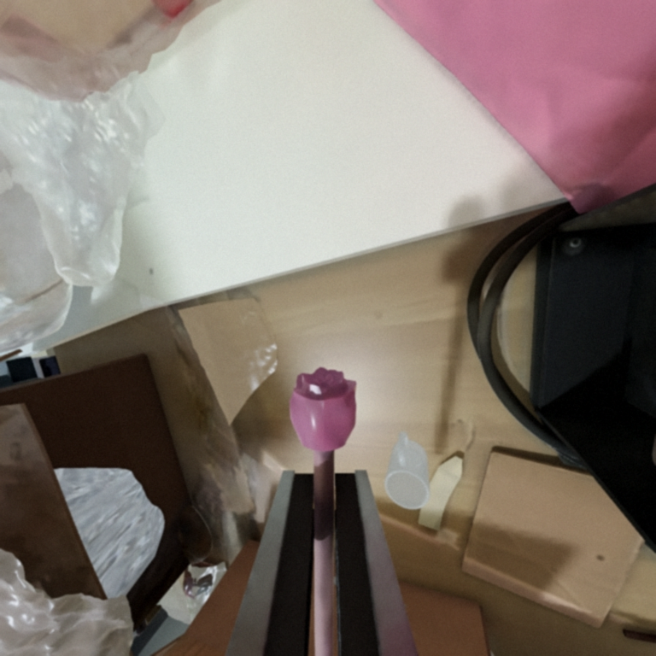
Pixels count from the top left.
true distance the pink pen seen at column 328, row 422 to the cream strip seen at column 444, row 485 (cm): 22.8
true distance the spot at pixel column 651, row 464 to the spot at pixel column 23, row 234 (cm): 53.9
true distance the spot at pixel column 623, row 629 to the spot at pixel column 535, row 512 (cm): 11.4
